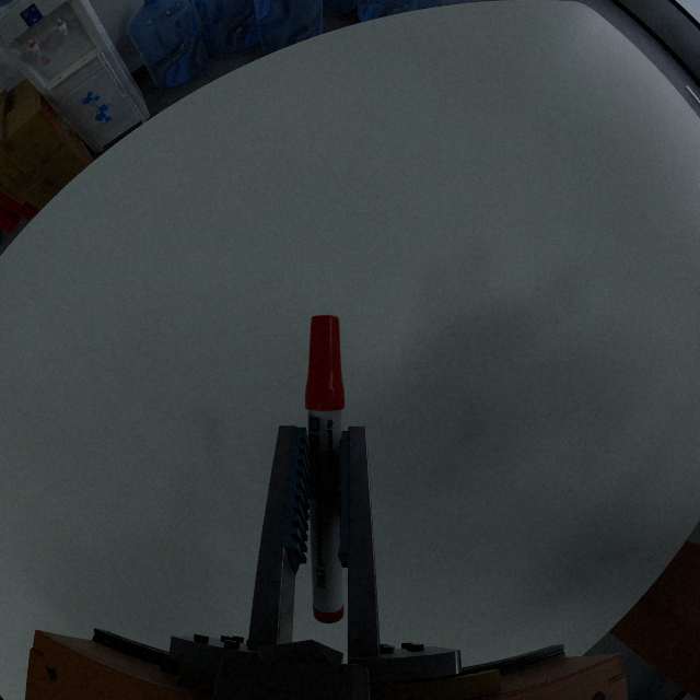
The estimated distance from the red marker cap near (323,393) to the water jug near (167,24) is 150.0cm.
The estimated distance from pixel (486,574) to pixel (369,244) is 26.6cm.
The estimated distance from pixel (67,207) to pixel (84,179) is 3.1cm.
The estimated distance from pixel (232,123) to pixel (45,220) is 20.9cm.
